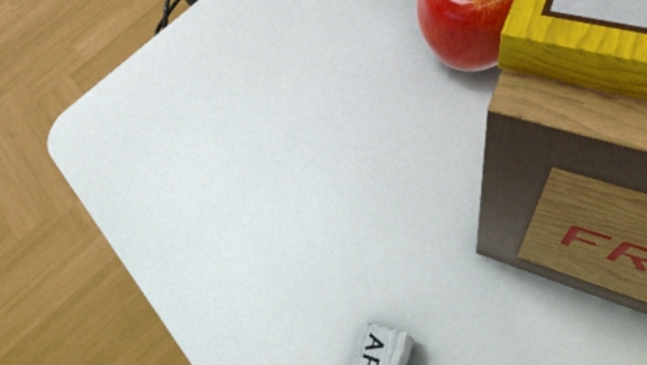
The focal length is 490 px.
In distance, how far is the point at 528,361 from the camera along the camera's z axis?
0.842ft

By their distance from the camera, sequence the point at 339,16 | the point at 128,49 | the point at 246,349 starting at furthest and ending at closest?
the point at 128,49 > the point at 339,16 > the point at 246,349

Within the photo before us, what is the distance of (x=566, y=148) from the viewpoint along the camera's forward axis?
0.14 meters

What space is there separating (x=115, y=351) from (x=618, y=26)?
47.02 inches

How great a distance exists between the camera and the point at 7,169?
4.602 ft

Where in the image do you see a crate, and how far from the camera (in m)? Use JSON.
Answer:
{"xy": [557, 160], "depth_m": 0.147}

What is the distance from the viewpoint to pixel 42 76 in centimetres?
151.2

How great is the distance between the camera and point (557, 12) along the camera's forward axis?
0.414 feet

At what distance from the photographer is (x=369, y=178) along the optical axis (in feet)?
1.06

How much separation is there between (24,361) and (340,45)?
1.17m

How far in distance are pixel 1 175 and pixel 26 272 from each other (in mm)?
317

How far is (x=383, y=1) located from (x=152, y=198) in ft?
0.74

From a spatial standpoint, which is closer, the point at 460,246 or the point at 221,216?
the point at 460,246

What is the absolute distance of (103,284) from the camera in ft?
3.88

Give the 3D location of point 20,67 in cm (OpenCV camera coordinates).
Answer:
(-91.4, -34.8, 155.2)

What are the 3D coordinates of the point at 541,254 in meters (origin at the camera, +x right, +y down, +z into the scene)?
(0.106, 0.035, 0.234)

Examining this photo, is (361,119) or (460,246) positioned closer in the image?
(460,246)

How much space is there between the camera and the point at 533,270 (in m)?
0.26
